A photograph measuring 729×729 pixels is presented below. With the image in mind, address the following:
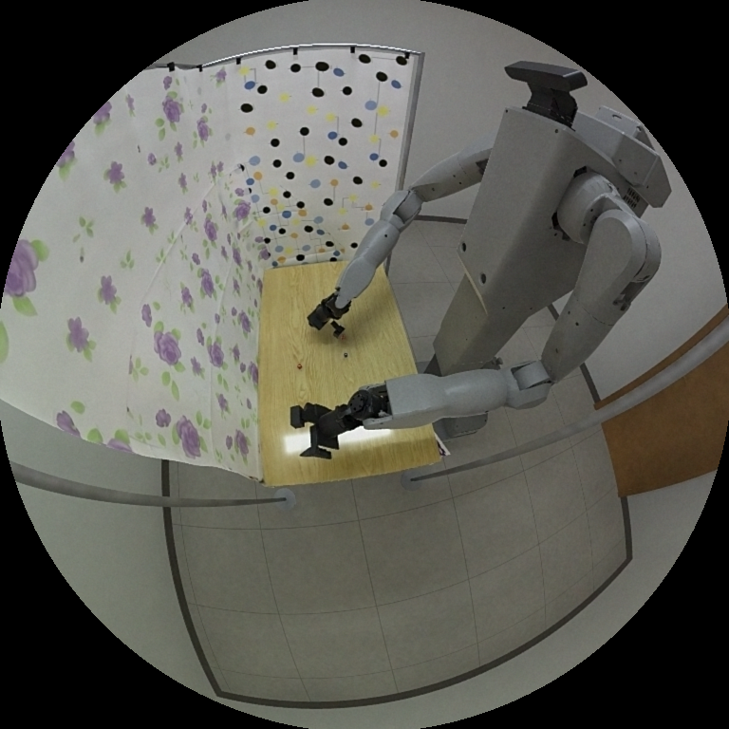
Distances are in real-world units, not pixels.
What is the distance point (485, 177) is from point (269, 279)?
3.386 ft

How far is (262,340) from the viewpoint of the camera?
3.170ft

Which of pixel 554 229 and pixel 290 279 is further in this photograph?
pixel 290 279

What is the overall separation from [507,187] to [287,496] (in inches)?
65.49

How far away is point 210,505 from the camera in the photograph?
0.51 meters

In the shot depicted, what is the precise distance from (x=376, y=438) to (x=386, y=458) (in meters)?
0.08

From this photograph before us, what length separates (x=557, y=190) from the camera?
27.3 centimetres

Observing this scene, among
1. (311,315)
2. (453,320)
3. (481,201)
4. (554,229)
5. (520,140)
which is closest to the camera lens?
(520,140)

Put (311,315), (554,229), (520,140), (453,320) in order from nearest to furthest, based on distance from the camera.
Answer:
(520,140) < (554,229) < (453,320) < (311,315)

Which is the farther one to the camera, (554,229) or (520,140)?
(554,229)

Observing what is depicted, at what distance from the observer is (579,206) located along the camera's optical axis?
0.26 meters

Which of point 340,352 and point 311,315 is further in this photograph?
point 340,352

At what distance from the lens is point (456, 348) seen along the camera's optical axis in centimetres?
81.7

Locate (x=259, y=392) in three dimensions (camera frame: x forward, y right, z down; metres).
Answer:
(0.861, -0.379, 0.101)

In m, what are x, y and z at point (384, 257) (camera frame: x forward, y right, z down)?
(0.777, 0.067, -0.348)

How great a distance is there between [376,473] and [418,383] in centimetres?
40.1

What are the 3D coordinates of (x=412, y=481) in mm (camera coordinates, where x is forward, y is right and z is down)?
(1411, 291, 711)

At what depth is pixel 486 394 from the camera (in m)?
0.50

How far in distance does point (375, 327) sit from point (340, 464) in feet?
1.80

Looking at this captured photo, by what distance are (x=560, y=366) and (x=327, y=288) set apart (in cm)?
97.1

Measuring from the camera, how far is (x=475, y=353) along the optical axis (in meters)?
0.78

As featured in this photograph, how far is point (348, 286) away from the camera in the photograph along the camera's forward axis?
75.0 centimetres

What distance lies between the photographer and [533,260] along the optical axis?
0.43 metres
